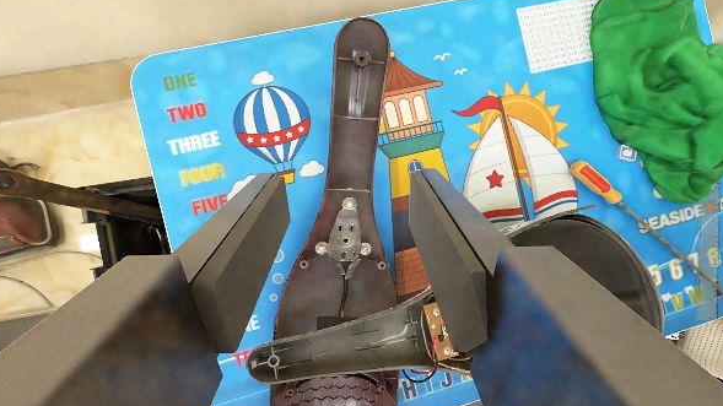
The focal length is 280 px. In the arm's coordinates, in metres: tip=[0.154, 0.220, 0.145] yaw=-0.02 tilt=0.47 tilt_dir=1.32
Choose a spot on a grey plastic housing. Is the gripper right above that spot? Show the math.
Grey plastic housing: pixel (377, 337)
Going straight down, the gripper lands at: (332, 202)
Error right in the image ~ 0.030 m
Error up in the image ~ -0.100 m
Image right, in the arm's axes = (cos(yaw), sin(yaw)) = (cos(-0.02), sin(-0.02)) = (1.000, -0.020)
Image up, in the arm's axes = (-sin(yaw), cos(yaw)) = (0.020, 1.000)
Move = error right * image right + error up * image up = 0.030 * (1.000, -0.020) + (-0.100) * (0.020, 1.000) = (0.028, -0.101) m
Target = tip + move = (0.154, 0.220) + (0.028, -0.101) = (0.182, 0.119) m
Distance to move = sqrt(0.028**2 + (-0.101)**2) = 0.105 m
Lined up (within 0.02 m)? 0.105 >= 0.02, so no
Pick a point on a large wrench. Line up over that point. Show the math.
Large wrench: pixel (145, 211)
Going straight down, the gripper lands at: (332, 202)
Error right in the image ~ -0.267 m
Error up in the image ~ -0.005 m
Image right, in the arm's axes = (cos(yaw), sin(yaw)) = (cos(-0.02), sin(-0.02)) = (1.000, -0.020)
Image up, in the arm's axes = (-sin(yaw), cos(yaw)) = (0.020, 1.000)
Move = error right * image right + error up * image up = -0.267 * (1.000, -0.020) + (-0.005) * (0.020, 1.000) = (-0.267, 0.000) m
Target = tip + move = (0.154, 0.220) + (-0.267, 0.000) = (-0.113, 0.220) m
Distance to move = sqrt((-0.267)**2 + 0.000**2) = 0.267 m
Lined up before moving (within 0.02 m)? 0.267 >= 0.02, so no
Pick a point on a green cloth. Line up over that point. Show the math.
Green cloth: pixel (678, 125)
Going straight down, the gripper lands at: (332, 202)
Error right in the image ~ 0.331 m
Error up in the image ~ 0.065 m
Image right, in the arm's axes = (cos(yaw), sin(yaw)) = (cos(-0.02), sin(-0.02)) = (1.000, -0.020)
Image up, in the arm's axes = (-sin(yaw), cos(yaw)) = (0.020, 1.000)
Move = error right * image right + error up * image up = 0.331 * (1.000, -0.020) + 0.065 * (0.020, 1.000) = (0.332, 0.058) m
Target = tip + move = (0.154, 0.220) + (0.332, 0.058) = (0.486, 0.278) m
Distance to move = sqrt(0.332**2 + 0.058**2) = 0.337 m
Lined up before moving (within 0.02 m)? 0.337 >= 0.02, so no
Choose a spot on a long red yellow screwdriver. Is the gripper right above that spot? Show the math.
Long red yellow screwdriver: pixel (600, 185)
Going straight down, the gripper lands at: (332, 202)
Error right in the image ~ 0.271 m
Error up in the image ~ 0.009 m
Image right, in the arm's axes = (cos(yaw), sin(yaw)) = (cos(-0.02), sin(-0.02)) = (1.000, -0.020)
Image up, in the arm's axes = (-sin(yaw), cos(yaw)) = (0.020, 1.000)
Move = error right * image right + error up * image up = 0.271 * (1.000, -0.020) + 0.009 * (0.020, 1.000) = (0.271, 0.004) m
Target = tip + move = (0.154, 0.220) + (0.271, 0.004) = (0.425, 0.224) m
Distance to move = sqrt(0.271**2 + 0.004**2) = 0.271 m
Lined up (within 0.02 m)? 0.271 >= 0.02, so no
